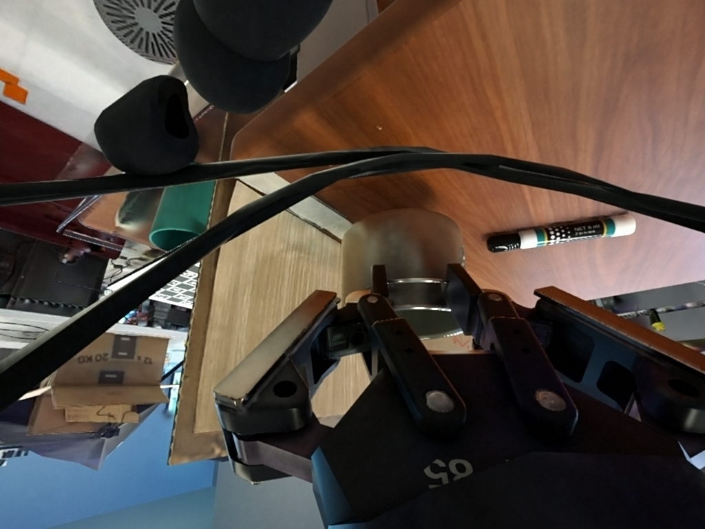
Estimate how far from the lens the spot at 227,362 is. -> 17.8 cm.
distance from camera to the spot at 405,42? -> 13.4 cm.
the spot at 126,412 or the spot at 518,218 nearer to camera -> The spot at 518,218.
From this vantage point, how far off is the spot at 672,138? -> 19.4 cm.
